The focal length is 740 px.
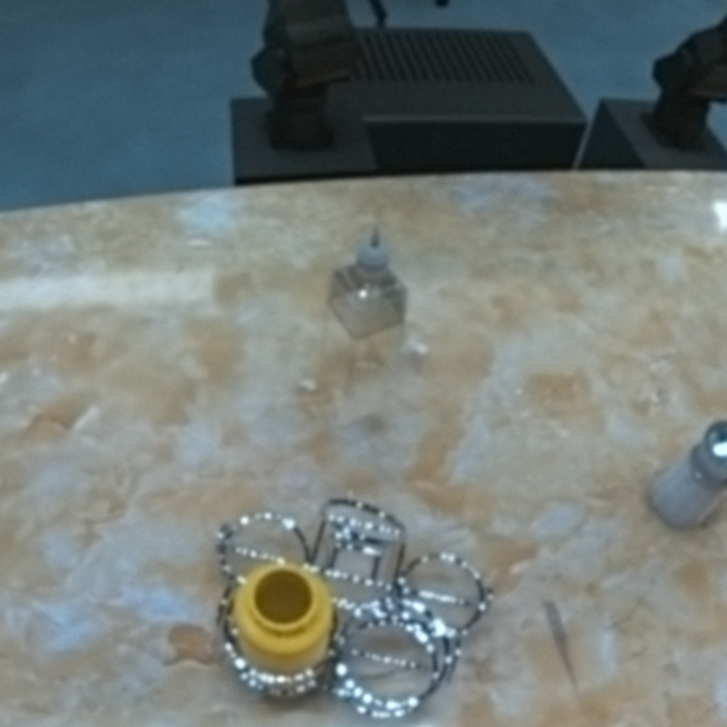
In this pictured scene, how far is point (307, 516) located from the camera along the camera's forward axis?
0.483 metres

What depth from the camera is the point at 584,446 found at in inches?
21.00

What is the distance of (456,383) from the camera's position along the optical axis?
0.558m

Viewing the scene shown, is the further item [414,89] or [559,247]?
[414,89]

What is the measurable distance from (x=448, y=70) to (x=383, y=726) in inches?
34.52

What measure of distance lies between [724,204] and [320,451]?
0.534m

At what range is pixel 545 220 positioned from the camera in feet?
2.234

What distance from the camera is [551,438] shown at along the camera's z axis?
1.757 feet

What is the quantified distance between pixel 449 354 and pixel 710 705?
325mm

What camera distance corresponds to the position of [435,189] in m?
0.692

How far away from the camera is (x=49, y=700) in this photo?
389mm

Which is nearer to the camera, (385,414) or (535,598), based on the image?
(535,598)

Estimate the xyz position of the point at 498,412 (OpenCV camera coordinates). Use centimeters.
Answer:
(10.1, 3.7, 54.5)

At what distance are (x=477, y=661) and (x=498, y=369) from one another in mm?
230

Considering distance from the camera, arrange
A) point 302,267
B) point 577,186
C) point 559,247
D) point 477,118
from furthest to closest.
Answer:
point 477,118
point 577,186
point 559,247
point 302,267

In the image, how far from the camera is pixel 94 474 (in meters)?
0.485

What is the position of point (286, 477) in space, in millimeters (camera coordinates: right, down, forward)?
(-52, 78, 499)
